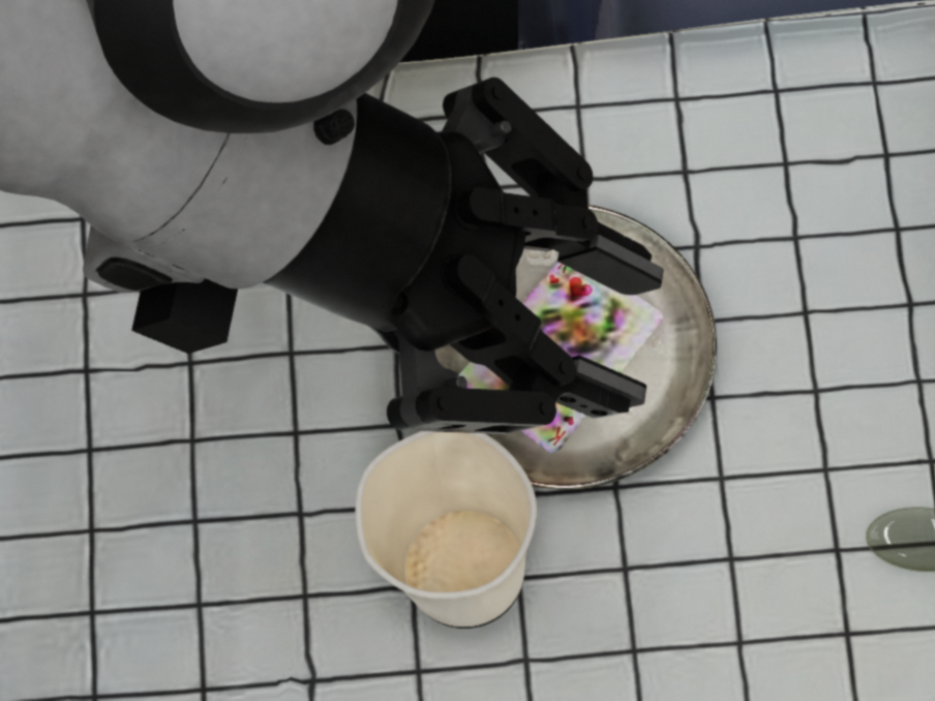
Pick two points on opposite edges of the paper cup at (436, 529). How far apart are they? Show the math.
Real span ~ 7.3 cm
Edges: (355, 526), (532, 533)
Span in the image = sqrt((532 - 355)**2 + (533 - 526)**2) = 177 px
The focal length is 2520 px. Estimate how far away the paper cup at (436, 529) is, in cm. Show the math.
Depth = focal length * real span / span in the image = 2520 * 7.3 / 177 = 103.9 cm
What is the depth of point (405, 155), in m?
0.86
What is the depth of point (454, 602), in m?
1.04
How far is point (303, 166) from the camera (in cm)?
82.1
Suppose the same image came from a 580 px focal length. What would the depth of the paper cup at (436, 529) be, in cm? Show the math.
Depth = focal length * real span / span in the image = 580 * 7.3 / 177 = 23.9 cm
